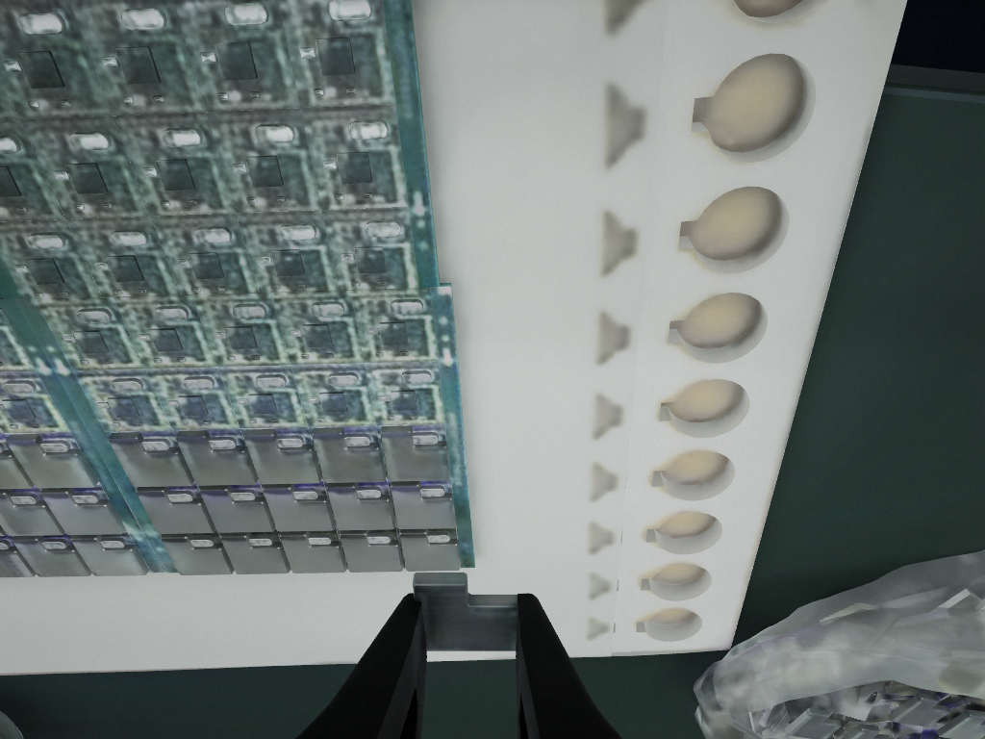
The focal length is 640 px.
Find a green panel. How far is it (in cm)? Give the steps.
Pixel: (271, 383)
Edges: (92, 439), (463, 426)
Size in the image = sqrt((463 - 92)^2 + (439 - 426)^2) = 371 px
Physical size: about 10.8 cm
Distance = focal length * physical size / size in the image = 640 * 10.8 / 371 = 18.6 cm
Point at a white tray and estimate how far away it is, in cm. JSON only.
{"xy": [705, 353], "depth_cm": 17.8}
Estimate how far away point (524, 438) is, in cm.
18.9
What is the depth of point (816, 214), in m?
0.149
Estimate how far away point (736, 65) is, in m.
0.130
